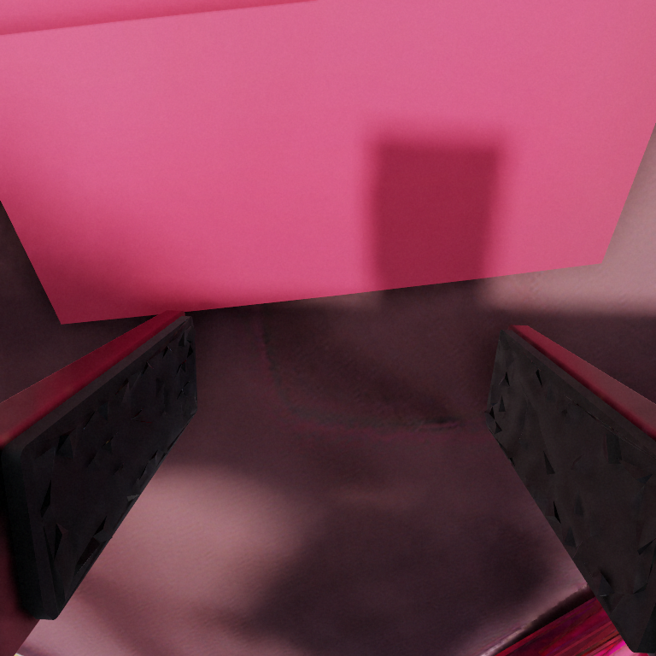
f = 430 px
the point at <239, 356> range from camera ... 11.8 cm.
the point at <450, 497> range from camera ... 14.4 cm.
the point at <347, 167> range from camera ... 9.2 cm.
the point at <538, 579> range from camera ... 16.3 cm.
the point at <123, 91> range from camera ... 8.0 cm.
